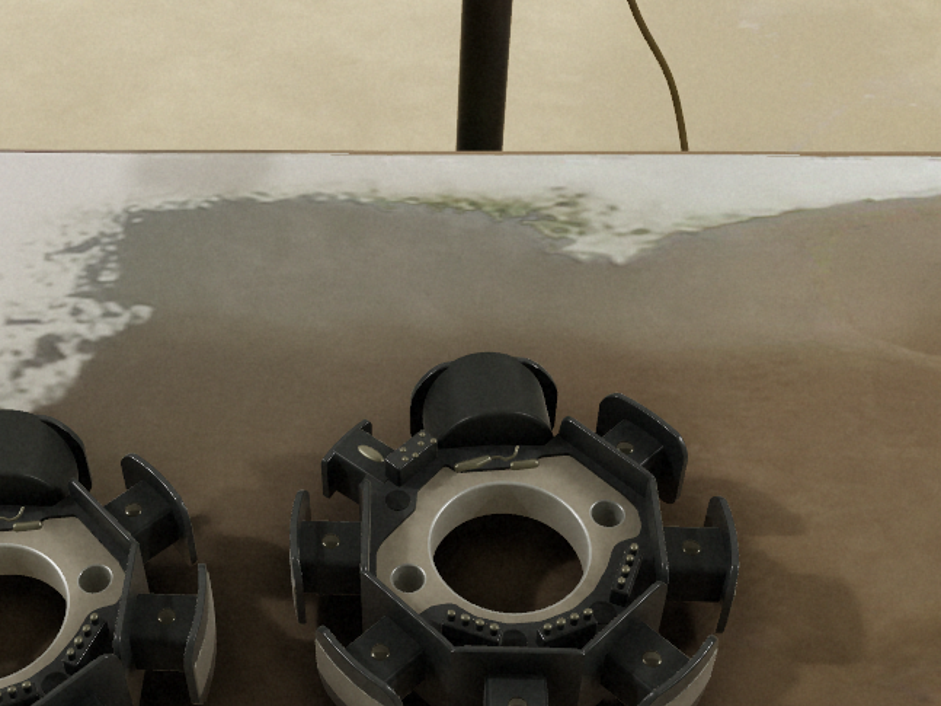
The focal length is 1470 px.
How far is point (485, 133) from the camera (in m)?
1.216
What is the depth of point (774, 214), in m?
0.382
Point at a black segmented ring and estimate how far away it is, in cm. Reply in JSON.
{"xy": [483, 424], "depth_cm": 29.3}
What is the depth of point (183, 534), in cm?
29.1
